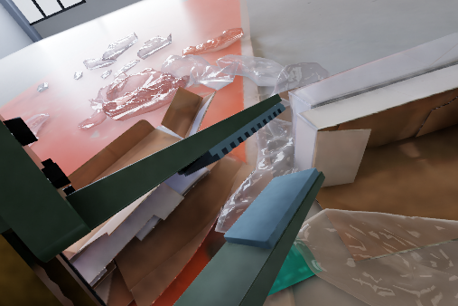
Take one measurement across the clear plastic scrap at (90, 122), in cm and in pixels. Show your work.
True span ≈ 8.4 cm
Edges: (81, 129), (104, 113)
Span in pixels = √((104 - 81)² + (129 - 113)²) = 28 px
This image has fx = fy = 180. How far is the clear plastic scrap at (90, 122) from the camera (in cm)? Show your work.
Distance = focal length · true span / span in pixels = 180 · 8.4 / 28 = 54.0 cm
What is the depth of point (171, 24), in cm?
121.0
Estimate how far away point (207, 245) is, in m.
0.226
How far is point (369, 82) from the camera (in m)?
0.196
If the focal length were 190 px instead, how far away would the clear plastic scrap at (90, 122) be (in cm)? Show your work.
Distance = focal length · true span / span in pixels = 190 · 8.4 / 28 = 57.0 cm
